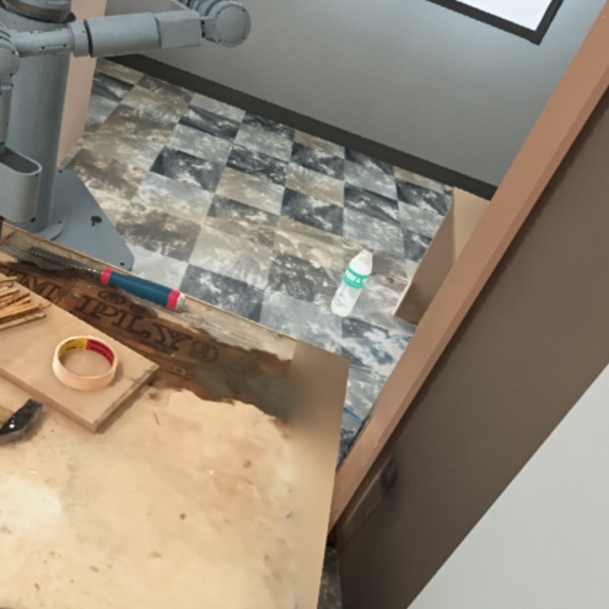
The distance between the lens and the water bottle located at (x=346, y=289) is 237.3 cm.
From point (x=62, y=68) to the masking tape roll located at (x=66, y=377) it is 77.9 cm.
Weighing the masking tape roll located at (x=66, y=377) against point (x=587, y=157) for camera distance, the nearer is the masking tape roll located at (x=66, y=377).
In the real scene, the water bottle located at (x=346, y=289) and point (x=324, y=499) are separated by 145.5 cm, point to point.
